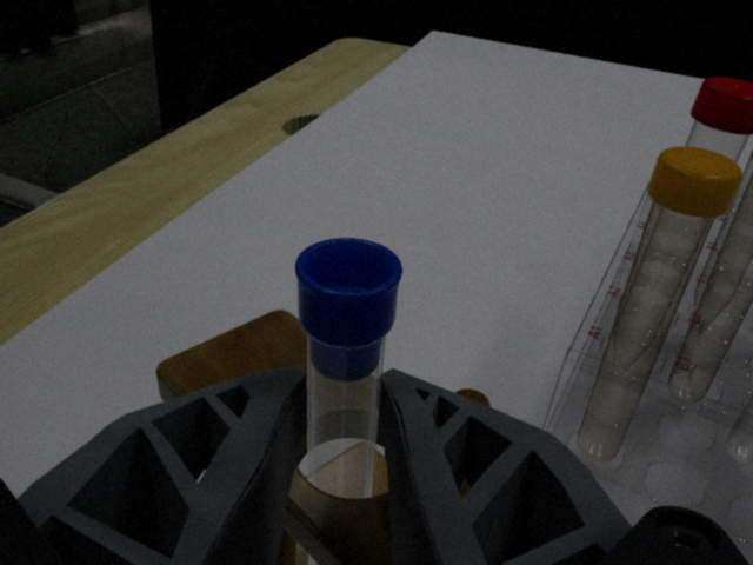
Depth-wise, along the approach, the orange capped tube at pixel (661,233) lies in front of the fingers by six centimetres.
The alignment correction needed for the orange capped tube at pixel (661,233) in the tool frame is eight centimetres to the right and one centimetre up.
